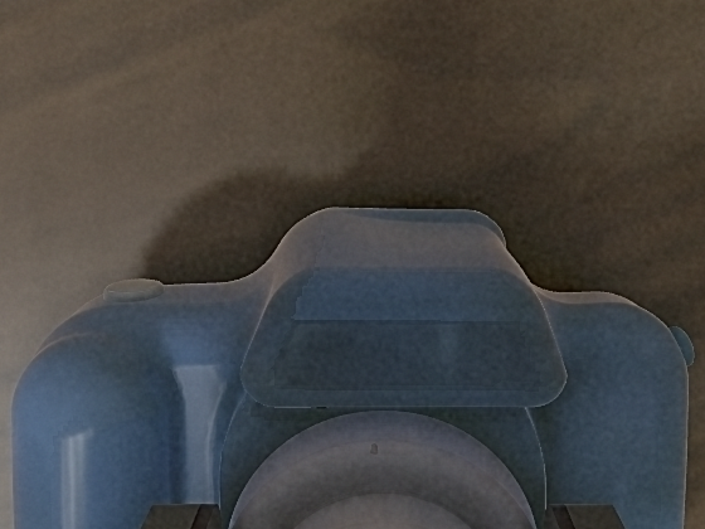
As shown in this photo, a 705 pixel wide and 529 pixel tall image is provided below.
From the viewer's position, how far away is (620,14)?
0.156 meters

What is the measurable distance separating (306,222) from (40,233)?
0.045m

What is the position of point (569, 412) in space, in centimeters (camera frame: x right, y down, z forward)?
(2.6, 1.8, 13.6)

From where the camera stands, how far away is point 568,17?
0.156 metres

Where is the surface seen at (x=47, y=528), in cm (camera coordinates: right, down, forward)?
(-3.5, 3.0, 13.0)

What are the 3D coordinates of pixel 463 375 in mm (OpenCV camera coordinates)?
(12, 12, 121)

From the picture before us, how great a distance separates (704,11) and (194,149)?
2.98 inches

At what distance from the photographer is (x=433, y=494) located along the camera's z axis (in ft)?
0.392

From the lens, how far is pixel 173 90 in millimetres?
160

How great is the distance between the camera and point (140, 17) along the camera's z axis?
0.520ft

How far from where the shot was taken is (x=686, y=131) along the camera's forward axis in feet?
0.522

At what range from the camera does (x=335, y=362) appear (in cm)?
12.1

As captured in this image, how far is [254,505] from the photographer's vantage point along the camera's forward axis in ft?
0.396

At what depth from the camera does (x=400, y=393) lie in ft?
0.400
